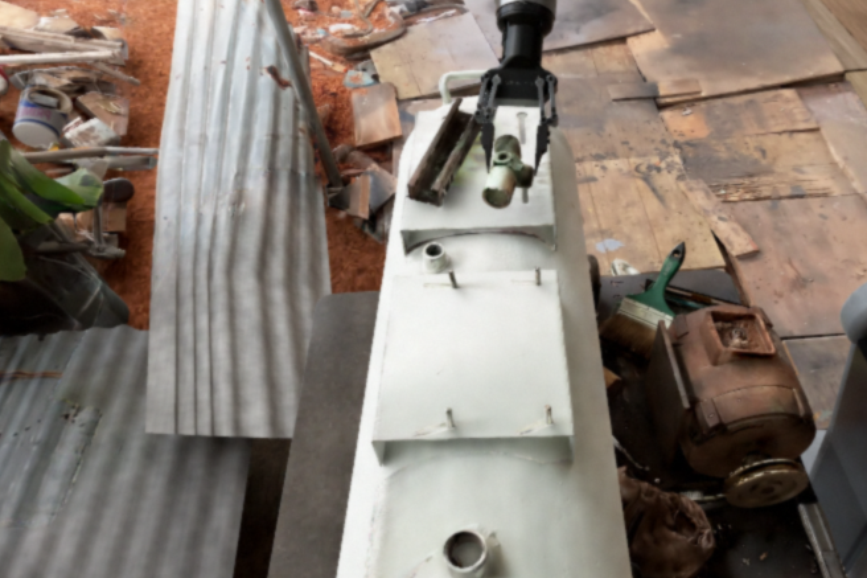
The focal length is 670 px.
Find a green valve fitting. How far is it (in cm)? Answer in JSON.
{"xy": [504, 165], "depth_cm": 77.8}
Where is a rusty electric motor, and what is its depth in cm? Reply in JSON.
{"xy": [751, 402], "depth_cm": 84.4}
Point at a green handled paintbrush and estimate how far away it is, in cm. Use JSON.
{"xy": [628, 322], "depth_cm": 112.4}
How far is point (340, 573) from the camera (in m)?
0.61
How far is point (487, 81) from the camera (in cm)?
79.7
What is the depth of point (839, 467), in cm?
112.3
